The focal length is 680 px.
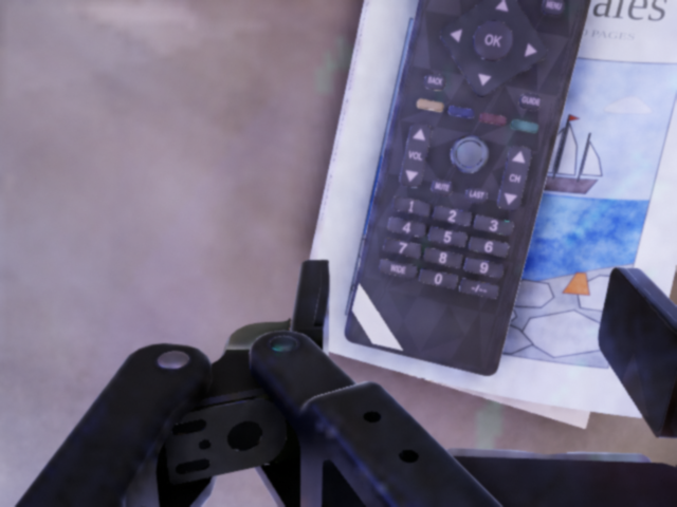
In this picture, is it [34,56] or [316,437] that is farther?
[34,56]

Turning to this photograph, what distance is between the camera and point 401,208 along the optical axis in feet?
0.764

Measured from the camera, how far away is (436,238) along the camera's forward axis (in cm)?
23.2

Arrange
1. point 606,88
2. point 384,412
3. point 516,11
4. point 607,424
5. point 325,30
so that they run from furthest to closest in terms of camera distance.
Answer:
point 607,424 > point 325,30 > point 606,88 > point 516,11 > point 384,412

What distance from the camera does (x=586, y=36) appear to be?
244 millimetres

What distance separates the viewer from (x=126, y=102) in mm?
259

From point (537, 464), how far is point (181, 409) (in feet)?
0.173

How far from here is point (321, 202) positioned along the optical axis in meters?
0.272

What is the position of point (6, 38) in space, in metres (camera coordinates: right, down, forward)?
(-0.122, -0.079, 0.252)

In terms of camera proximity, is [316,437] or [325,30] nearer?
[316,437]

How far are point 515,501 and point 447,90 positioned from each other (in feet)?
0.547

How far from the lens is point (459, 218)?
231 mm

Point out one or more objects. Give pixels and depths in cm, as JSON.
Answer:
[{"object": "black remote", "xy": [433, 270], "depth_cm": 23.3}]

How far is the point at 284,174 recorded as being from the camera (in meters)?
0.269

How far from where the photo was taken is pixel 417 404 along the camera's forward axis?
0.293 m

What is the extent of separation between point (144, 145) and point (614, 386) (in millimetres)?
190

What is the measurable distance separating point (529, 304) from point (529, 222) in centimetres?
3.6

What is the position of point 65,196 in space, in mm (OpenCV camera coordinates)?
(-105, -22, 262)
